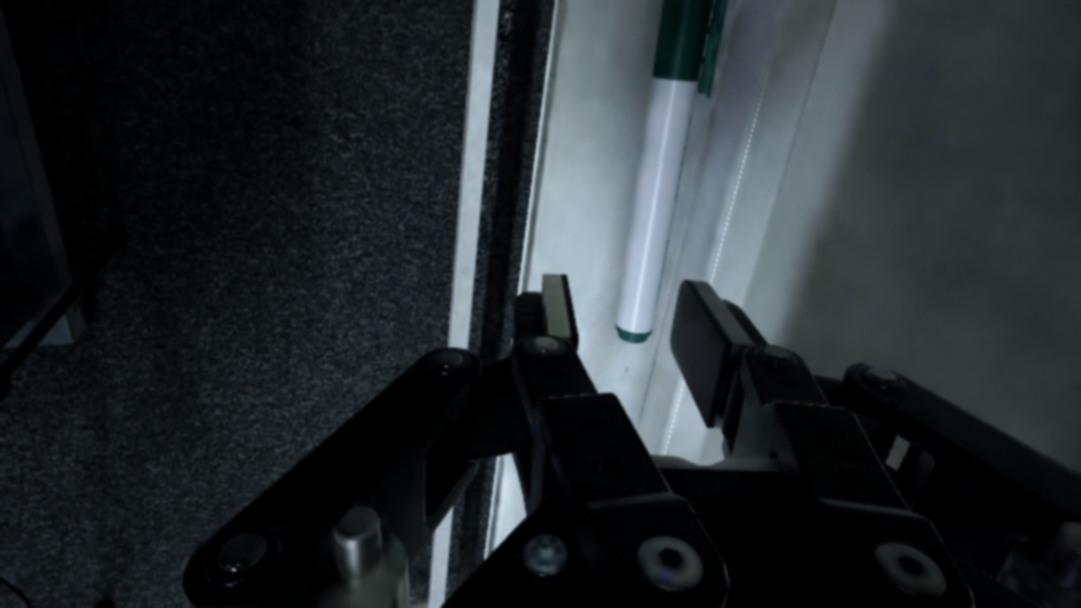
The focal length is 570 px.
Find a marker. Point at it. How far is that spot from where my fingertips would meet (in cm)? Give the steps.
Where the fingertips would meet: pixel (618, 309), depth ≈ 16.0 cm
Marker: pixel (669, 123), depth ≈ 21.3 cm
Ahead = object depth - fingertip depth = 21.3 - 16.0 = 5.3 cm
Right of the fingertips ≈ 2.6 cm
Down from the fingertips ≈ -6.9 cm
Straight-line distance = √(ahead² + right² + down²) = √(5.3² + 2.6² + (-6.9)²) = 9.1 cm
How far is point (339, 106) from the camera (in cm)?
78.5
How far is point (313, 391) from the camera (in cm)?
95.2
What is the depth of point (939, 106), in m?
0.445
